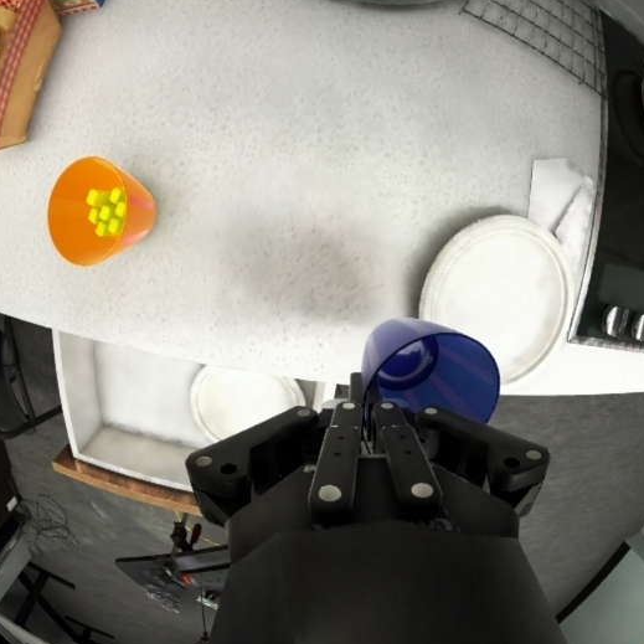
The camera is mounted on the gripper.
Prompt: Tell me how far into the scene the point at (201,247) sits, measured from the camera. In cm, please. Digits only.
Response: 28.0

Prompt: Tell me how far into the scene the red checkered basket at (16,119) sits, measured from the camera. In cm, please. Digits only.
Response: 19.9

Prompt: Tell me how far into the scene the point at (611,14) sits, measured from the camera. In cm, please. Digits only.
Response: 19.7

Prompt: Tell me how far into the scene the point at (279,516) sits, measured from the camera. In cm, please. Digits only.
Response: 8.3

